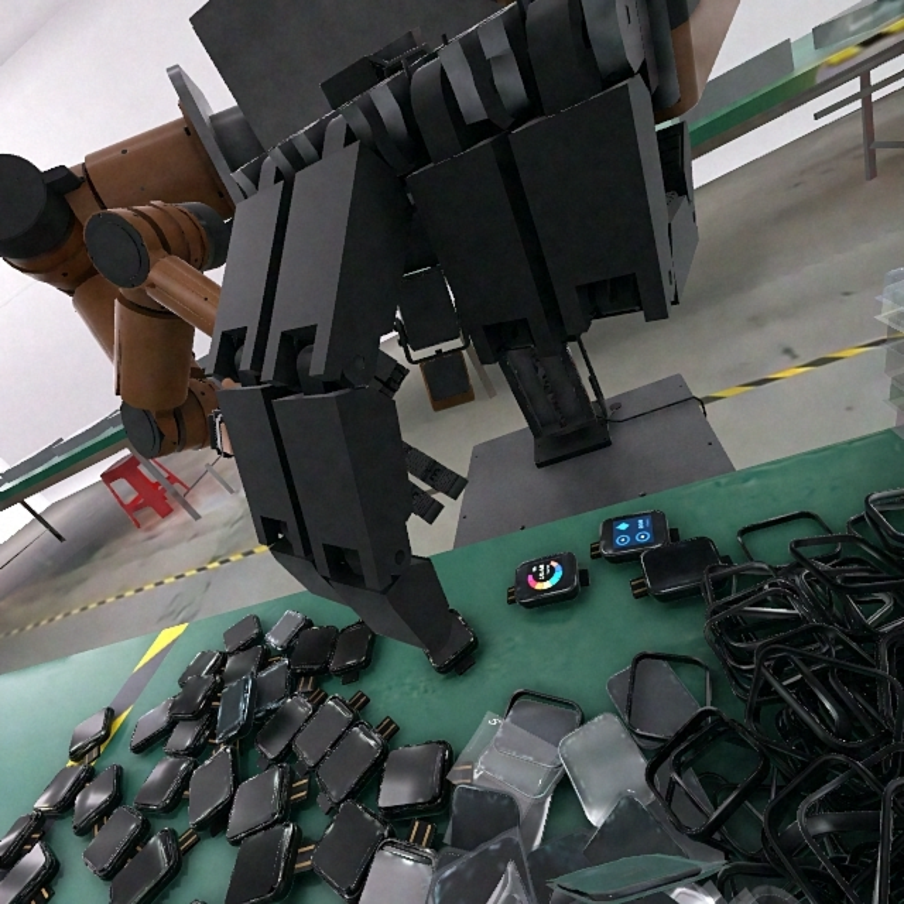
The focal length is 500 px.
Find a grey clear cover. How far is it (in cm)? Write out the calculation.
Location: (605, 767)
Opposite edges: (571, 783), (641, 750)
Apparent size = sqrt((641 - 571)**2 + (783 - 750)**2) = 77 px
True size ~ 3.5 cm
Depth = focal length * true size / apparent size = 500 * 3.5 / 77 = 22.7 cm
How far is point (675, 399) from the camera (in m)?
1.078
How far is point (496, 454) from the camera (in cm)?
125.0
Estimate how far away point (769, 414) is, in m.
1.513
